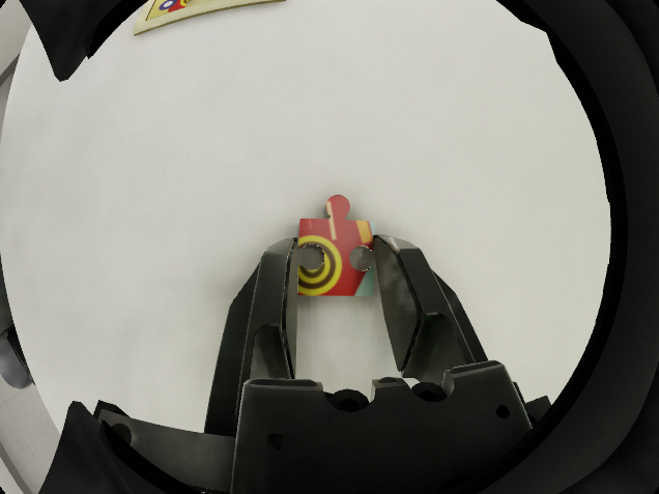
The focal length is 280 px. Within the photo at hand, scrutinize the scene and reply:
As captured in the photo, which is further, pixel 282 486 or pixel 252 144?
pixel 252 144

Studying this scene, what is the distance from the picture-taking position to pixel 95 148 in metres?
0.112

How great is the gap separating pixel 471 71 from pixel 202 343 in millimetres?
200

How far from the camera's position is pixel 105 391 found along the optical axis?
9.9 cm

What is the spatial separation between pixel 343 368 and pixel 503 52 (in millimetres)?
215

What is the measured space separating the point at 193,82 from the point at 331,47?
0.075m

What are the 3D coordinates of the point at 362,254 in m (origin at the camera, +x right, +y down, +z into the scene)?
(0.013, 0.003, 0.113)

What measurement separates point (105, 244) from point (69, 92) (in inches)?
5.12

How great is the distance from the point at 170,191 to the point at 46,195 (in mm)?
102

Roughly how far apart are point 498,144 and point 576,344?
0.415 feet

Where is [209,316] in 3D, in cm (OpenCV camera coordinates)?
(-5.0, 2.9, 10.7)

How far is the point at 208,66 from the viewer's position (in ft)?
0.391

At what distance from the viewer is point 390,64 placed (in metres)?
0.124

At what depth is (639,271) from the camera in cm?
0.9

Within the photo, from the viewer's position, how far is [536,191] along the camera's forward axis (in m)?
0.121

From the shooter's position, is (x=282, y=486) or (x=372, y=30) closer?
(x=282, y=486)

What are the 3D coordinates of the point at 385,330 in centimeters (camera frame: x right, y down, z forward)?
(2.3, 3.4, 11.0)

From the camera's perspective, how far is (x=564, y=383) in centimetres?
11.1

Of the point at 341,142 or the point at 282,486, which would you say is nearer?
the point at 282,486

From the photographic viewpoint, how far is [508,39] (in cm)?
13.5

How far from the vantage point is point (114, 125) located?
0.114m
